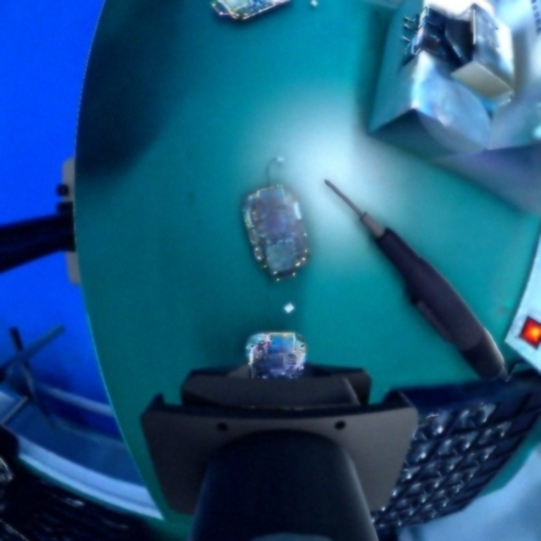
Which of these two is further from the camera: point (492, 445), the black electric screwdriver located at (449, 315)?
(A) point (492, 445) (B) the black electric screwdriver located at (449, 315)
A
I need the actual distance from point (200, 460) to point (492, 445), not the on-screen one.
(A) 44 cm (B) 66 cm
A
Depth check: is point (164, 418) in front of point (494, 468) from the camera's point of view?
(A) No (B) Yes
B
